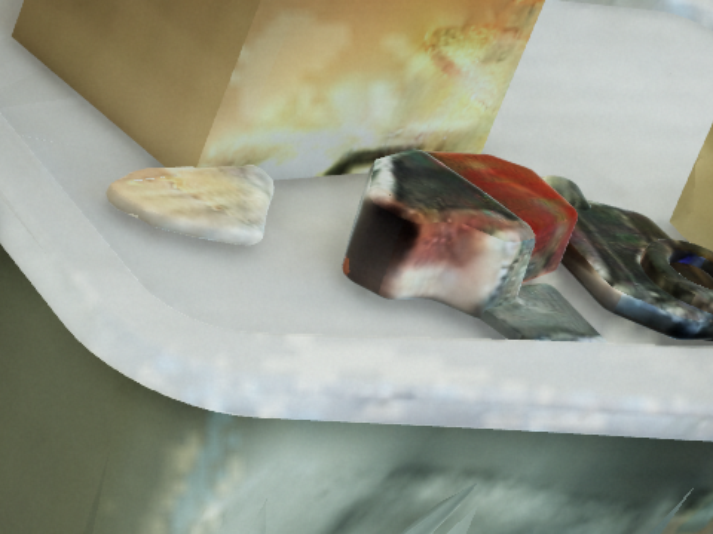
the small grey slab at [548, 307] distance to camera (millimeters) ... 1188
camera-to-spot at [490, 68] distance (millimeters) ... 1254
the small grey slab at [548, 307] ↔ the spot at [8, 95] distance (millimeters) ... 189
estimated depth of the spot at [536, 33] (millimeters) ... 1417
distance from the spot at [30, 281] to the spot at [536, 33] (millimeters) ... 373
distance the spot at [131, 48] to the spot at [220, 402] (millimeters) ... 166
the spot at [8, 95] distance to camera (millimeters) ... 1190
